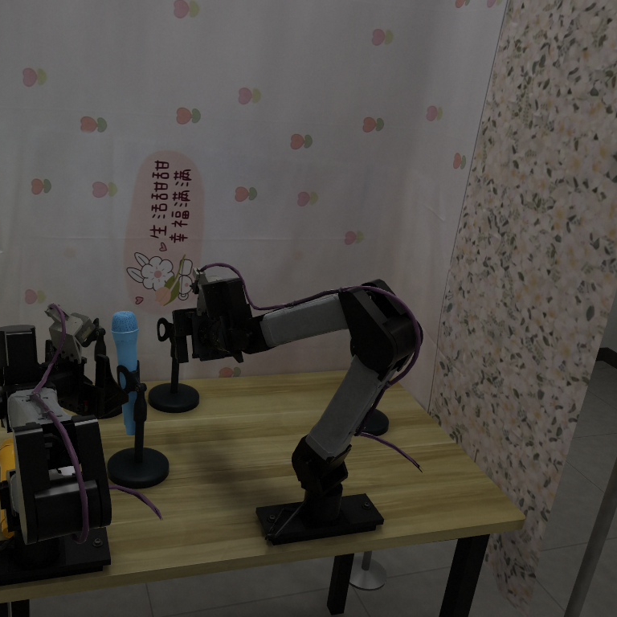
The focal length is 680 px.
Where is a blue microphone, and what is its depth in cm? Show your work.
Location: (125, 323)
Edges: (122, 365), (125, 311)
Apparent size = sqrt((125 - 122)^2 + (365 - 311)^2) = 54 px
Real size: about 9.7 cm
Distance = focal length * real size / apparent size = 680 * 9.7 / 54 = 122.1 cm
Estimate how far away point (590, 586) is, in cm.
217.4
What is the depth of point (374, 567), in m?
2.13
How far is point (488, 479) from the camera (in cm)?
136.3
